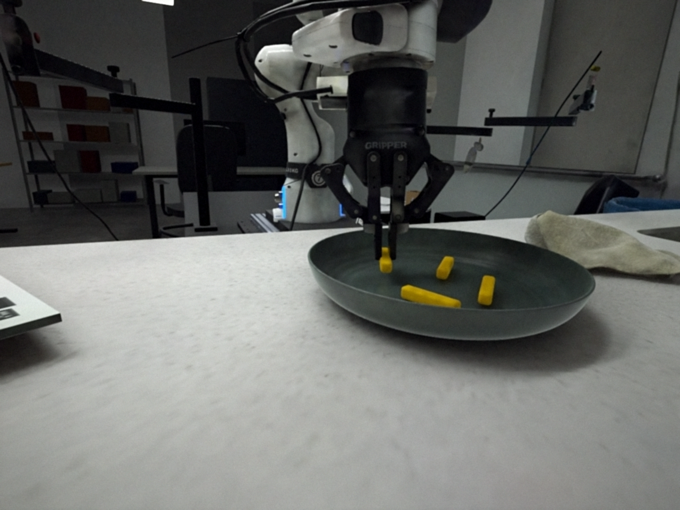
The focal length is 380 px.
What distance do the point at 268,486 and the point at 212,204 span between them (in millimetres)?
1399

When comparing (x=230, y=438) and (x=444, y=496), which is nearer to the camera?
(x=444, y=496)

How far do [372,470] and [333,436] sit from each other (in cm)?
2.6

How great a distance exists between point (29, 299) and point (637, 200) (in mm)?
1918

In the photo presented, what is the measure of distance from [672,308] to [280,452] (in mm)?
376

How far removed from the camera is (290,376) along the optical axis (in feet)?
0.75

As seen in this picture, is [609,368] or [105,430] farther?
[609,368]

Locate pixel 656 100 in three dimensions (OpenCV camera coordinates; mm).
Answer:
(1408, -687, 1676)

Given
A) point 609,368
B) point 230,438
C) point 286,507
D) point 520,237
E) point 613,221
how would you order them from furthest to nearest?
point 613,221 → point 520,237 → point 609,368 → point 230,438 → point 286,507

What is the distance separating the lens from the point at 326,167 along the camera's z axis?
14.22 inches

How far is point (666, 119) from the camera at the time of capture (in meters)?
1.65

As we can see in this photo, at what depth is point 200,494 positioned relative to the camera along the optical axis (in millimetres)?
150

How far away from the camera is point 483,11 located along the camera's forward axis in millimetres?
399

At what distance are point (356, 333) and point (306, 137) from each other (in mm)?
653

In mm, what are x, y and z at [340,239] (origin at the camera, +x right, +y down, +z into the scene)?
(1, -18, 432)

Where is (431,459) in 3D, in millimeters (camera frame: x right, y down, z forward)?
(41, 92, 170)

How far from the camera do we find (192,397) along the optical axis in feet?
0.68

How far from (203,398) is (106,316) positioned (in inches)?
5.75

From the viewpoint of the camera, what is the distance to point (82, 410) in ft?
0.64

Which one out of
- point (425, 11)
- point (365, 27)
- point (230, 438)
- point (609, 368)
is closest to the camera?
point (230, 438)

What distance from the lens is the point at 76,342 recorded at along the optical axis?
10.16 inches

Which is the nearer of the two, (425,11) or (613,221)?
(425,11)

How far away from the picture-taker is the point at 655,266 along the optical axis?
415mm
